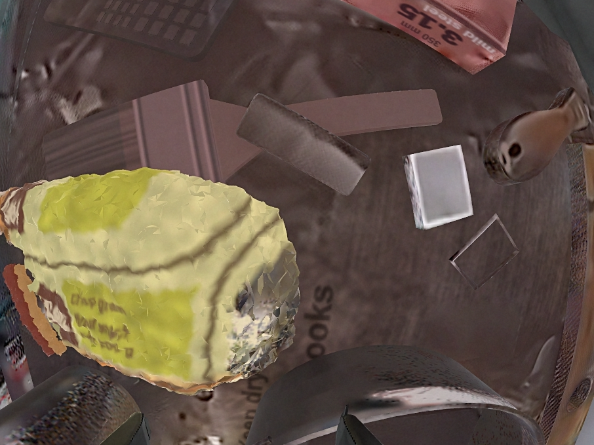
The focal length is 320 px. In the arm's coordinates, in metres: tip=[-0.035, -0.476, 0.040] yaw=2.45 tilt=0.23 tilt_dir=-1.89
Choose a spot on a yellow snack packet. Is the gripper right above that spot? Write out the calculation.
Yellow snack packet: at (137, 291)
Going straight down, the gripper lands at: (258, 342)
Error right in the picture ≈ -0.055 m
Error up in the picture ≈ 0.027 m
Picture right, in the arm's axes = (cos(yaw), sin(yaw)) = (cos(2.45), sin(2.45)) = (-0.770, 0.638)
Picture up, in the arm's axes = (-sin(yaw), cos(yaw)) = (-0.638, -0.770)
Move = error right · picture right + error up · picture up = -0.055 · (-0.770, 0.638) + 0.027 · (-0.638, -0.770) = (0.025, -0.056) m
New position = tip + move = (-0.035, -0.476) + (0.025, -0.056) = (-0.010, -0.532) m
Distance to move = √(0.025² + (-0.056)²) = 0.061 m
Lined up (within 0.02 m)? 0.061 ≥ 0.02, so no
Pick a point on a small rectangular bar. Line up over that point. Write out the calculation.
Small rectangular bar: at (347, 167)
Going straight down, the gripper lands at: (258, 342)
Error right in the picture ≈ 0.043 m
Error up in the picture ≈ 0.089 m
Picture right, in the arm's axes = (cos(yaw), sin(yaw)) = (cos(2.45), sin(2.45)) = (-0.770, 0.638)
Picture up, in the arm's axes = (-sin(yaw), cos(yaw)) = (-0.638, -0.770)
Move = error right · picture right + error up · picture up = 0.043 · (-0.770, 0.638) + 0.089 · (-0.638, -0.770) = (-0.090, -0.041) m
New position = tip + move = (-0.035, -0.476) + (-0.090, -0.041) = (-0.125, -0.517) m
Distance to move = √((-0.090)² + (-0.041)²) = 0.099 m
Lined up already (within 0.02 m)? 0.099 ≥ 0.02, so no
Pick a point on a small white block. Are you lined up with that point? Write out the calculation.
Small white block: at (442, 193)
Going straight down, the gripper lands at: (258, 342)
Error right in the picture ≈ 0.101 m
Error up in the picture ≈ 0.080 m
Picture right, in the arm's axes = (cos(yaw), sin(yaw)) = (cos(2.45), sin(2.45)) = (-0.770, 0.638)
Picture up, in the arm's axes = (-sin(yaw), cos(yaw)) = (-0.638, -0.770)
Move = error right · picture right + error up · picture up = 0.101 · (-0.770, 0.638) + 0.080 · (-0.638, -0.770) = (-0.129, 0.003) m
New position = tip + move = (-0.035, -0.476) + (-0.129, 0.003) = (-0.164, -0.473) m
Distance to move = √((-0.129)² + 0.003²) = 0.129 m
Lined up (within 0.02 m)? 0.129 ≥ 0.02, so no
